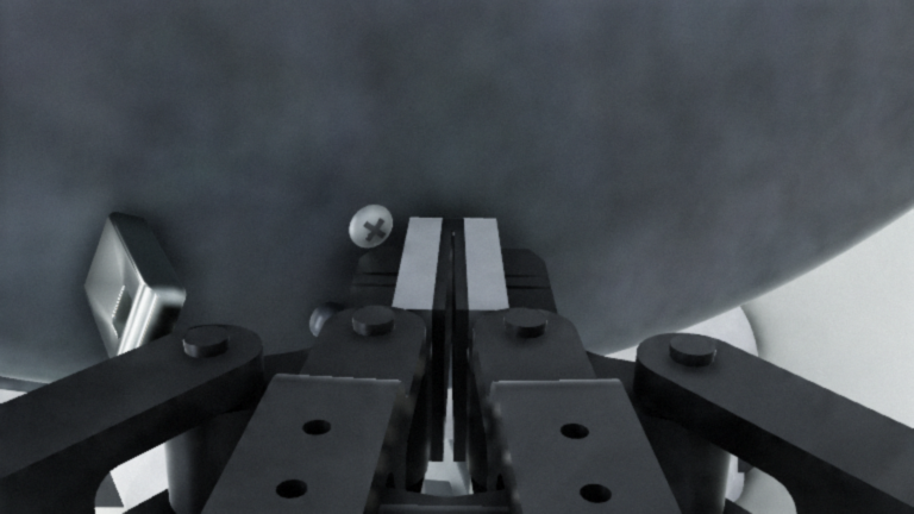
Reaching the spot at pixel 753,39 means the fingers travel 0.053 metres right, 0.032 metres up and 0.038 metres forward.
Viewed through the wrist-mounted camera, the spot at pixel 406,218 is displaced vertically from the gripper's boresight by 0.009 metres up.
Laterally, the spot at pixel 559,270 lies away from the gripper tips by 0.019 metres right.
